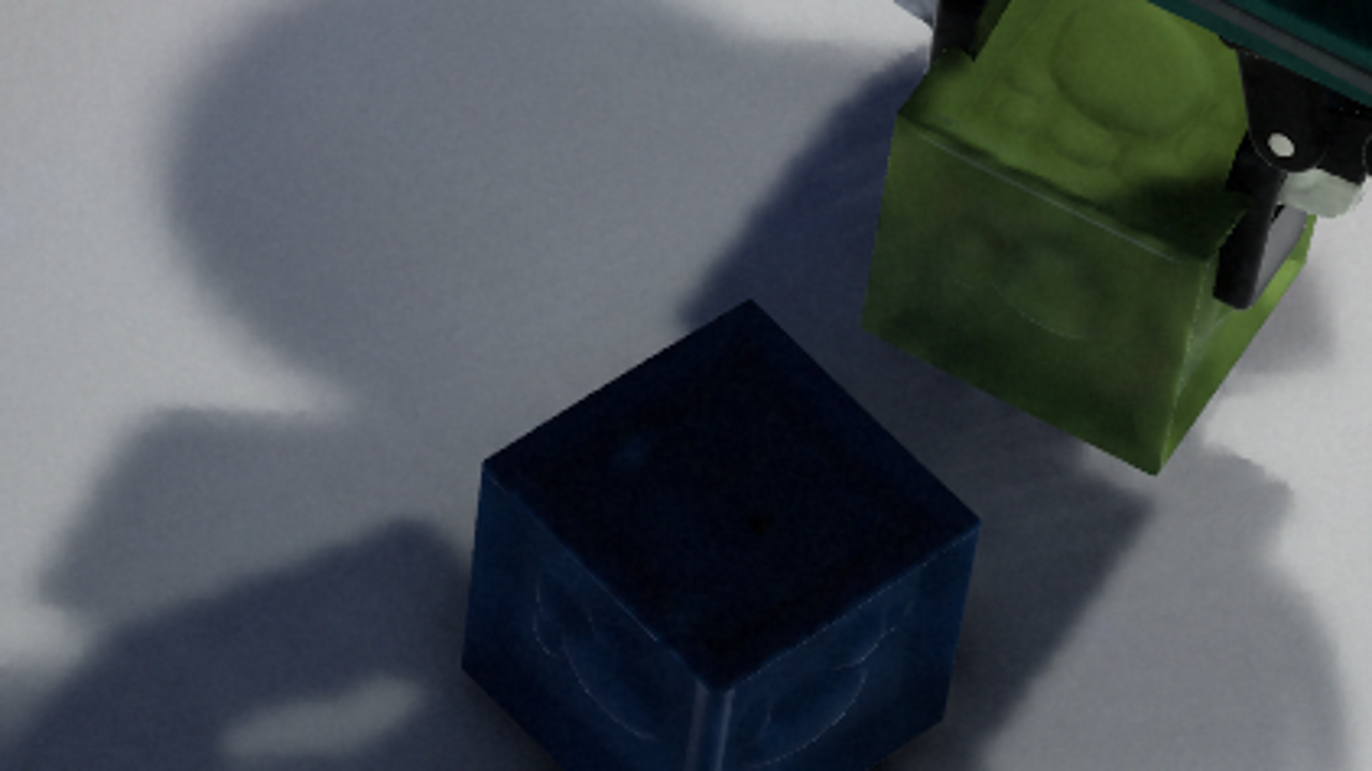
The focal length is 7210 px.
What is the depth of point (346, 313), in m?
1.173
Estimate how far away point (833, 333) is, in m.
1.184
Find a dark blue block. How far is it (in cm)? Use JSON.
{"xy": [648, 541], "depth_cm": 108.8}
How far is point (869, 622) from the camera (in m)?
1.097
